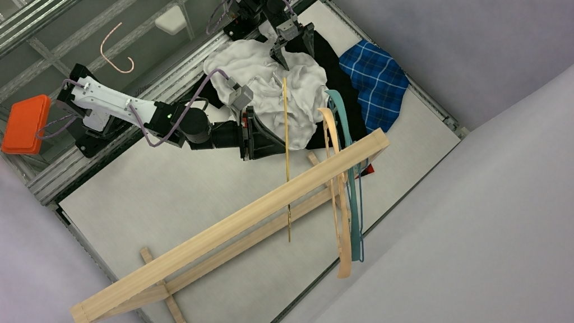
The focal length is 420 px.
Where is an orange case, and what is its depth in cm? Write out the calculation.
Location: (21, 119)
Opposite edges: (19, 154), (32, 97)
Apparent span = sqrt((32 - 19)^2 + (154 - 97)^2) = 58 px
Actual span: about 18.5 cm
Distance from the camera = focal length * actual span / apparent span = 420 * 18.5 / 58 = 134.0 cm
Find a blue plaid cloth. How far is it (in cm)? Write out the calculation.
Location: (383, 72)
Opposite edges: (361, 41), (394, 122)
Apparent span = sqrt((394 - 361)^2 + (122 - 41)^2) = 87 px
Actual span: about 30.8 cm
Distance from the camera = focal length * actual span / apparent span = 420 * 30.8 / 87 = 148.7 cm
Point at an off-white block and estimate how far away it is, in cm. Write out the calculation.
Location: (172, 18)
Opposite edges: (161, 29), (182, 14)
Apparent span = sqrt((182 - 161)^2 + (29 - 14)^2) = 26 px
Actual span: about 8.9 cm
Distance from the camera = focal length * actual span / apparent span = 420 * 8.9 / 26 = 143.8 cm
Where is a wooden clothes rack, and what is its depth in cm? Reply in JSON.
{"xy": [145, 277], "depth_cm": 69.8}
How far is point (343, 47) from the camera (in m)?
1.48
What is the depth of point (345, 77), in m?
1.40
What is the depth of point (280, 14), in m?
1.27
